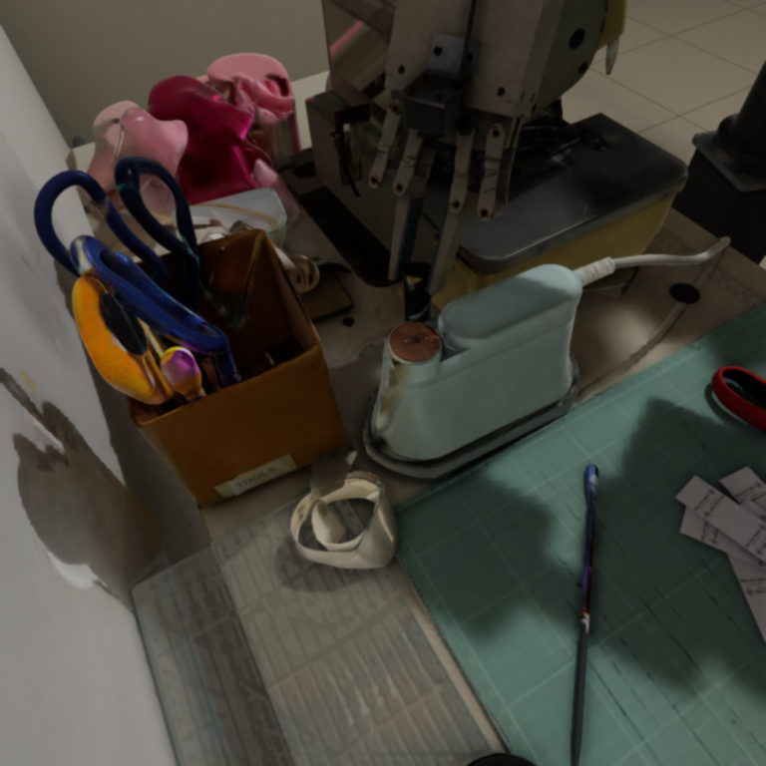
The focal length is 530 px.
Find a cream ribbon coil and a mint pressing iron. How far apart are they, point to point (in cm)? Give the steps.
Cream ribbon coil: pixel (369, 544), depth ≈ 34.6 cm
Mint pressing iron: pixel (448, 412), depth ≈ 36.1 cm
Difference across the image ≈ 10.0 cm
Depth difference = 36.1 - 34.6 = 1.5 cm
Distance = √(difference across the image² + depth difference²) = √(10.0² + 1.5²) = 10.1 cm
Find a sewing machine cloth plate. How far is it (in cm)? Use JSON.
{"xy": [544, 178], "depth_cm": 44.7}
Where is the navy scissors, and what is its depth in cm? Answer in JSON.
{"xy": [129, 180], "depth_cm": 31.1}
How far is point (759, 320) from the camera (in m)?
0.467
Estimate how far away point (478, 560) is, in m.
0.357
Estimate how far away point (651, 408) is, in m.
0.420
